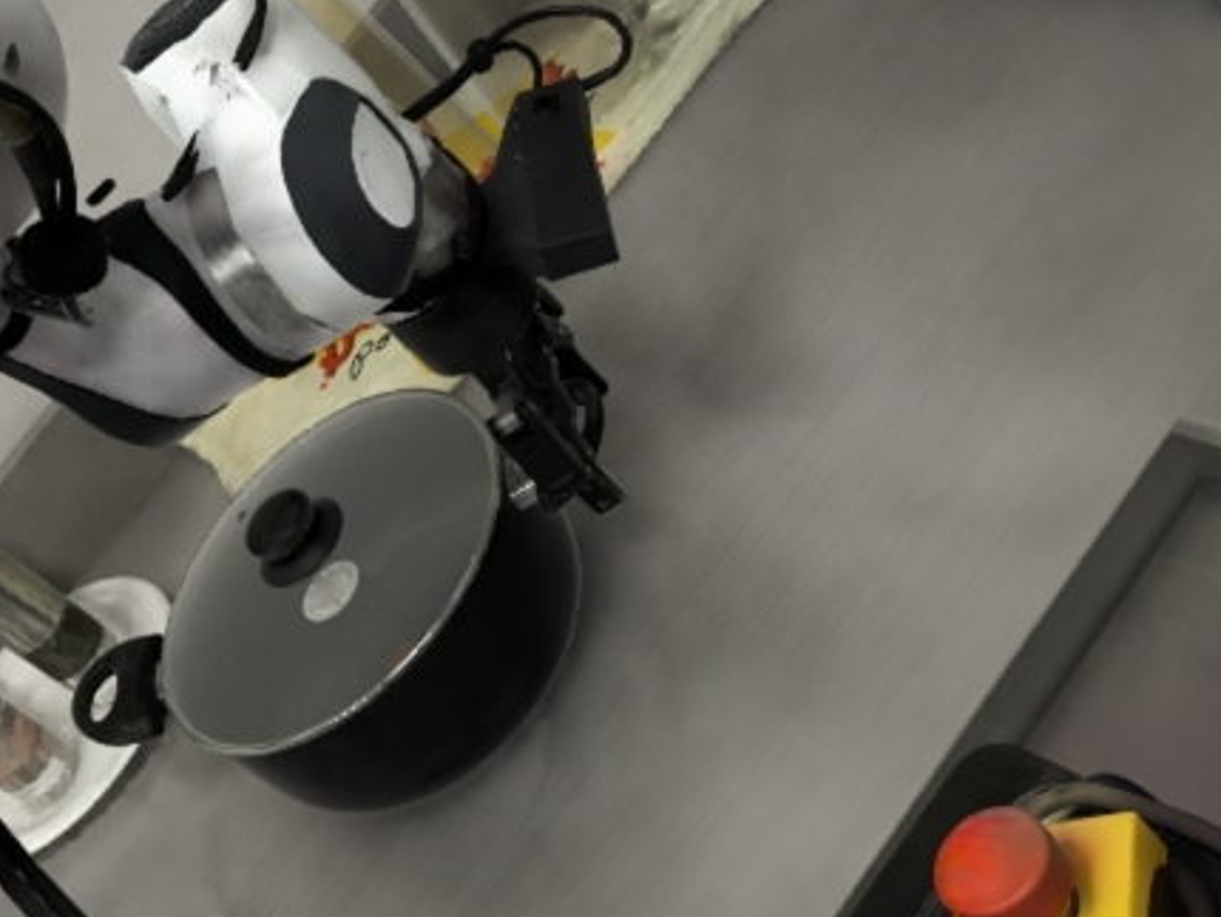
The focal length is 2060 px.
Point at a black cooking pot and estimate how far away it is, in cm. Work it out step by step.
Position in the image: (509, 671)
Endpoints: (314, 808), (567, 518)
Span in pixels = sqrt((567 - 314)^2 + (808 - 518)^2) = 385 px
Real span ≈ 21.7 cm
Depth = focal length * real span / span in pixels = 2060 * 21.7 / 385 = 116.1 cm
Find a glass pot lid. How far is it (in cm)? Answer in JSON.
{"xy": [339, 523], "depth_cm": 114.9}
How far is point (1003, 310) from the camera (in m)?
1.135
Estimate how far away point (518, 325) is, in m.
1.029
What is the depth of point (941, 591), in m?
1.046
